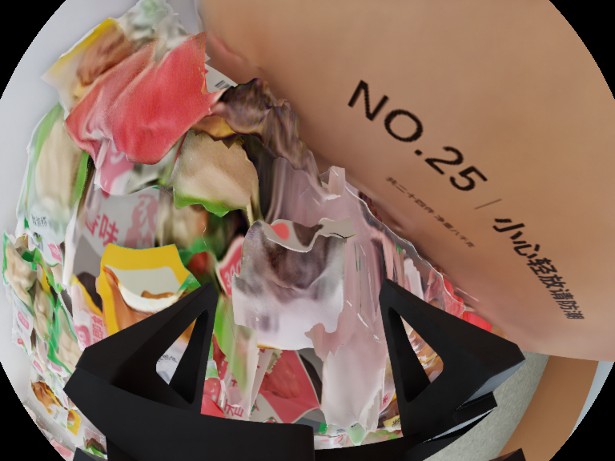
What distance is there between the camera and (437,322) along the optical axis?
65 mm

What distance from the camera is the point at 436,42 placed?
0.200 ft

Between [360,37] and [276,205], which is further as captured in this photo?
[276,205]

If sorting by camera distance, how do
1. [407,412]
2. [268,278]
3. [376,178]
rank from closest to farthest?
[407,412]
[268,278]
[376,178]

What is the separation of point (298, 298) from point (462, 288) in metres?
0.22

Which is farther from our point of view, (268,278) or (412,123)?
(268,278)

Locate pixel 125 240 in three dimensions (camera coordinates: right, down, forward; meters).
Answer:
(-0.127, 0.007, 0.125)

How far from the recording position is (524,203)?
0.297 ft

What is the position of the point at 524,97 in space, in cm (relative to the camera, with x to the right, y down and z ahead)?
(8.8, -5.4, 5.1)

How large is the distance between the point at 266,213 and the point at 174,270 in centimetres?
7.5

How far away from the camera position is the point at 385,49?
79 millimetres

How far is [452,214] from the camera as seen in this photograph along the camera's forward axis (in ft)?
0.47

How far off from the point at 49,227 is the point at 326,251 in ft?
0.71

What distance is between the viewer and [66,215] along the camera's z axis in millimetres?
103

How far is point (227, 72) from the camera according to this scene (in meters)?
0.19

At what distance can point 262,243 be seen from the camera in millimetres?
140

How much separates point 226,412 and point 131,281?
141mm
